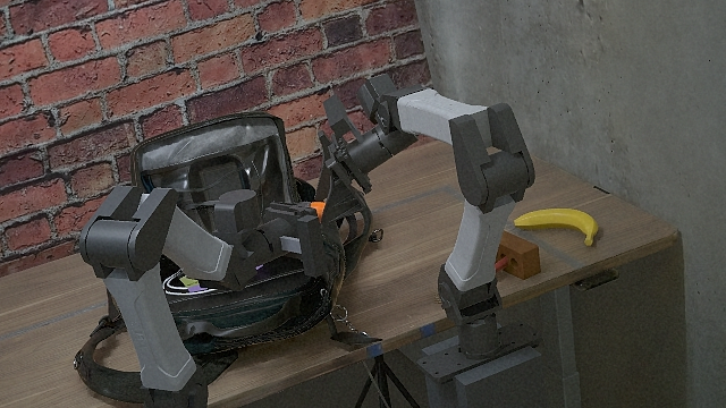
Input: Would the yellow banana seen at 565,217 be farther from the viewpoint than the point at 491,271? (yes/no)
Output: yes
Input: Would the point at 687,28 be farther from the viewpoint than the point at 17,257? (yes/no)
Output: no
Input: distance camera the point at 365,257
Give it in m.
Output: I'd say 2.42m.
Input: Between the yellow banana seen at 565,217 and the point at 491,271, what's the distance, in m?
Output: 0.47m or so.
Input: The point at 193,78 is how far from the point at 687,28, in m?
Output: Roughly 1.01m.
